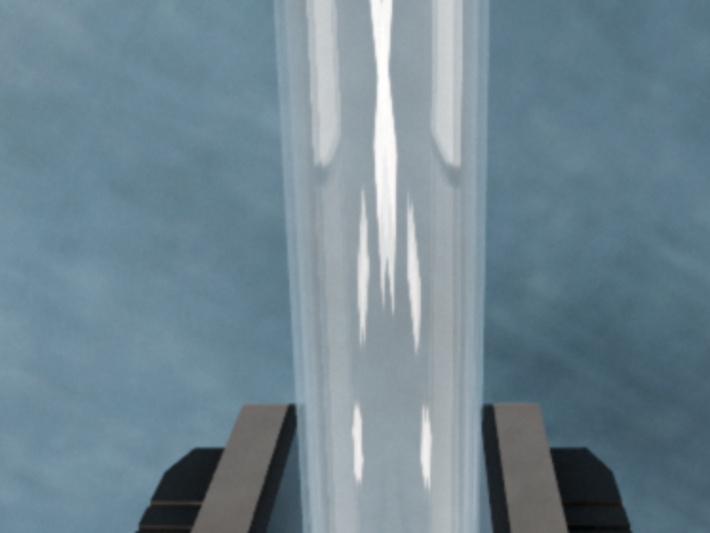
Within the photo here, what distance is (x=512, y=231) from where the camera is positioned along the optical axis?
0.182 m

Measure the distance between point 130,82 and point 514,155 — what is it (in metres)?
0.066

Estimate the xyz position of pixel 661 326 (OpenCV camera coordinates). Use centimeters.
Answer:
(5.7, 1.1, 18.7)

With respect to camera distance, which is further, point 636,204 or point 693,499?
point 693,499

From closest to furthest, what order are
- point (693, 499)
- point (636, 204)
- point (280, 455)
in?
point (280, 455)
point (636, 204)
point (693, 499)

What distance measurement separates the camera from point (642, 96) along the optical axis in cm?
17.2

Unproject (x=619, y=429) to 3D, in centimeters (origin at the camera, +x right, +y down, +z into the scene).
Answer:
(5.1, 3.1, 19.5)

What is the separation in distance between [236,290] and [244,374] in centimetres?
1.7

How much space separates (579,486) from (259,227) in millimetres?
96

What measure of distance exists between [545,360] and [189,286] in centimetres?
6.7

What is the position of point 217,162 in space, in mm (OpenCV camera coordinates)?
(-24, -18, 181)

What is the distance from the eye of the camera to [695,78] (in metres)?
0.171

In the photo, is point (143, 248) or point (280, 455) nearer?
point (280, 455)

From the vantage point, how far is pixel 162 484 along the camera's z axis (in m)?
0.106

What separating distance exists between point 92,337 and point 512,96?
0.291ft

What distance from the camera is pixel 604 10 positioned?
0.168 meters

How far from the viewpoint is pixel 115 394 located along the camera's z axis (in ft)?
0.651

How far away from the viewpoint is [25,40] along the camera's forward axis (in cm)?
17.6

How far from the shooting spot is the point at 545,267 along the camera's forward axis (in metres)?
0.184

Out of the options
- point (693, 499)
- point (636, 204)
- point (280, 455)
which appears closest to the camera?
point (280, 455)

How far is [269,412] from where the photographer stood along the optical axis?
11.2 centimetres

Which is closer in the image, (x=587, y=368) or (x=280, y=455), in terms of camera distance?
(x=280, y=455)

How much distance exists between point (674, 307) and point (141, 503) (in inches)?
4.34
